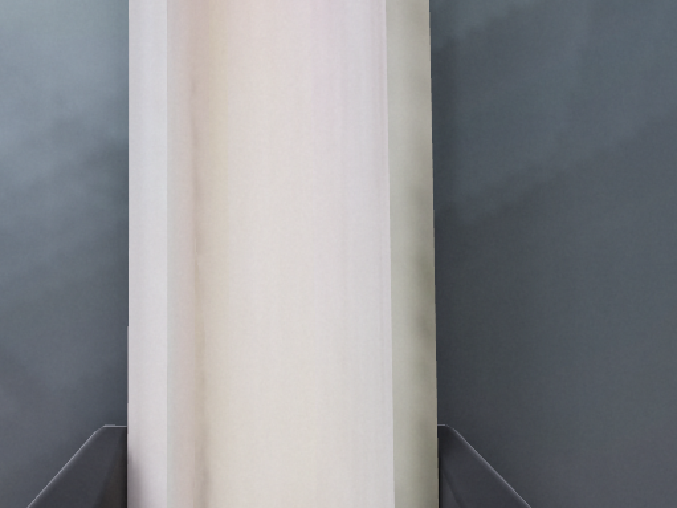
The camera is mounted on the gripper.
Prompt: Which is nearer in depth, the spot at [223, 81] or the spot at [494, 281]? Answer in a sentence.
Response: Comparing how far the spot at [223, 81] and the spot at [494, 281] are from the camera, the nearer is the spot at [223, 81].

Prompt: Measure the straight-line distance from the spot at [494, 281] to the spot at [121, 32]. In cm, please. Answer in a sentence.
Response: The straight-line distance between the spot at [494, 281] and the spot at [121, 32] is 6.6 cm.

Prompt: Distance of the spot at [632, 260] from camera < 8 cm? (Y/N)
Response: N

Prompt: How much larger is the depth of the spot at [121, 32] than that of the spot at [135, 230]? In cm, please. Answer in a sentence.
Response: Behind the spot at [135, 230], at a greater camera distance, sits the spot at [121, 32], by 4.8 cm.

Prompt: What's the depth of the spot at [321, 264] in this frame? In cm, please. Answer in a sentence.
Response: Seen from the camera, the spot at [321, 264] lies at a depth of 10.8 cm.

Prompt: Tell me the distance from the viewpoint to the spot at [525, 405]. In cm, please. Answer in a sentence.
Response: Along the camera's viewing axis, the spot at [525, 405] is 14.9 cm out.

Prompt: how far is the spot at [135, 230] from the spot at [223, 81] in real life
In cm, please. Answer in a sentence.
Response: The vector from the spot at [223, 81] to the spot at [135, 230] has a length of 2.2 cm.

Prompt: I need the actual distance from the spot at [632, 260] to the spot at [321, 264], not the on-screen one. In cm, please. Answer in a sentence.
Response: Going straight from the spot at [632, 260] to the spot at [321, 264] covers 6.3 cm.

